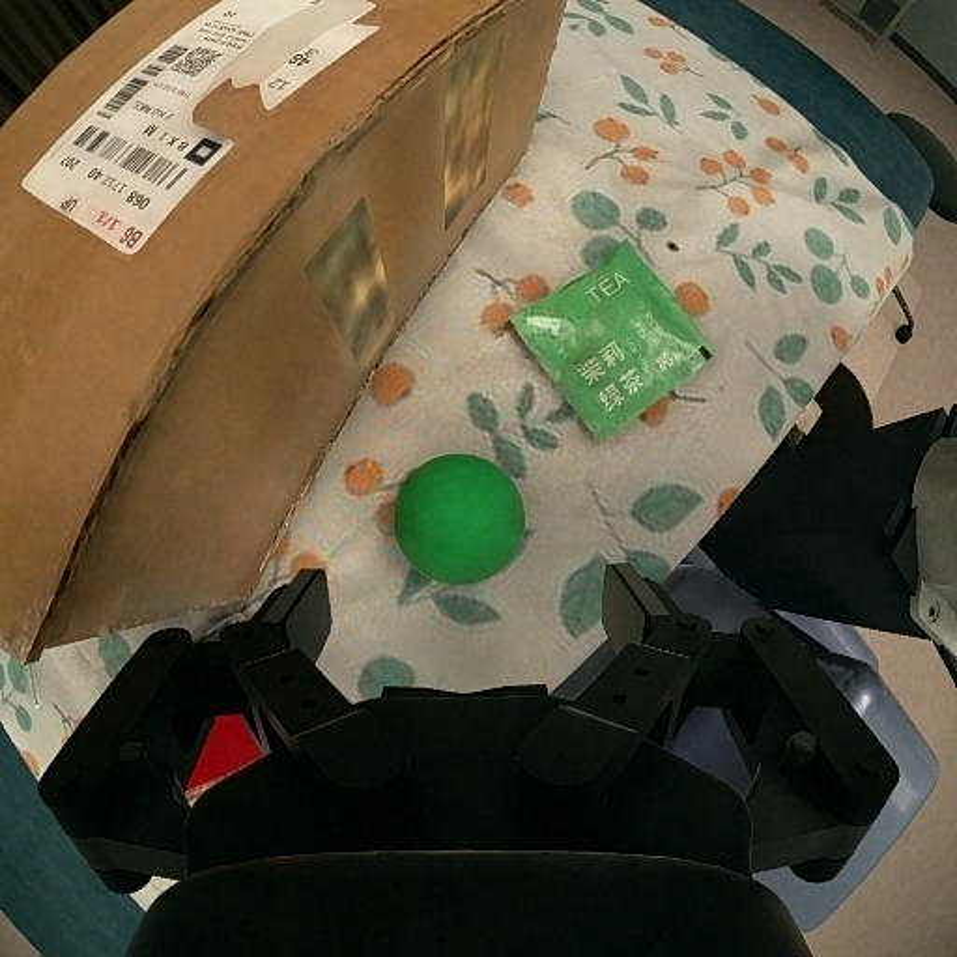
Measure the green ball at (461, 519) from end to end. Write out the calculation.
Actual span: about 6.0 cm
Opposite edges: (392, 519), (525, 519)
Apparent span = 525 - 392 = 133 px
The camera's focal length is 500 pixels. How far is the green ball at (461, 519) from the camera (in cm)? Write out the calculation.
Depth = focal length * actual span / apparent span = 500 * 6.0 / 133 = 22.6 cm
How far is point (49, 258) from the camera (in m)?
0.10
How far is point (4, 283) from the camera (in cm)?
9.6
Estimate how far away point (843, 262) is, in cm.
29.3
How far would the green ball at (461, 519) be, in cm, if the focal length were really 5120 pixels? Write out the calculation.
Depth = focal length * actual span / apparent span = 5120 * 6.0 / 133 = 231.0 cm
